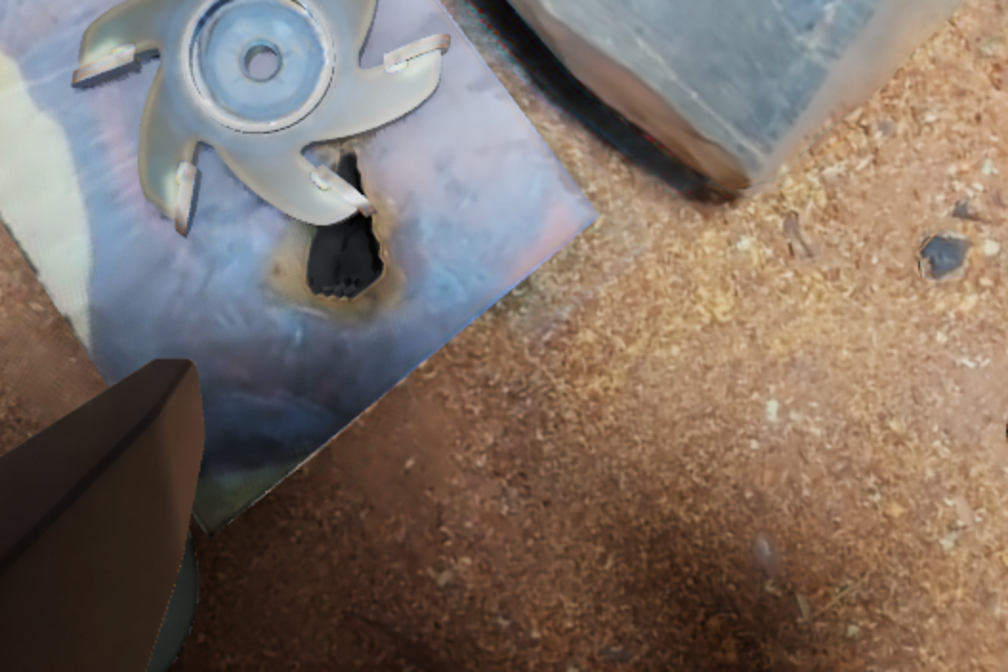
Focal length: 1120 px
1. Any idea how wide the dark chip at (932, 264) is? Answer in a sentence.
My estimate is 21 millimetres.
